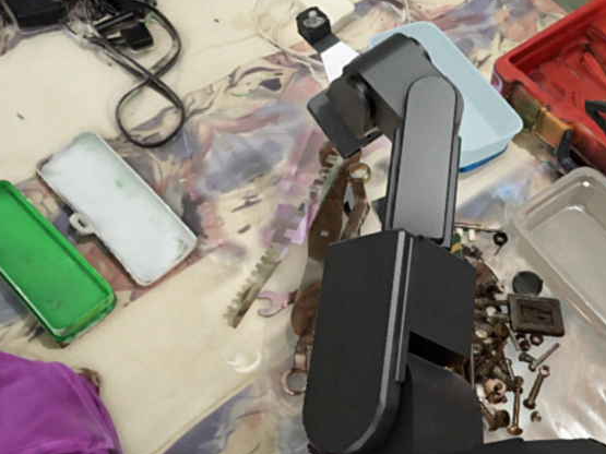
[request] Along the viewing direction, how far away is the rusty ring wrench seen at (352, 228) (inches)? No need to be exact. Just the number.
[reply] 40
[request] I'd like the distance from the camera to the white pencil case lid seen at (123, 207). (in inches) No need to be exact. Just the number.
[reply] 41
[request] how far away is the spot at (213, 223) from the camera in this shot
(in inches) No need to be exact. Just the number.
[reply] 41
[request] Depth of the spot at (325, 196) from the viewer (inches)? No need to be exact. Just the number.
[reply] 41
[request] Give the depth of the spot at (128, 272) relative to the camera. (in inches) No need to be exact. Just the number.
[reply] 39
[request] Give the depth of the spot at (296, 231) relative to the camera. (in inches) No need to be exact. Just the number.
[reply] 40
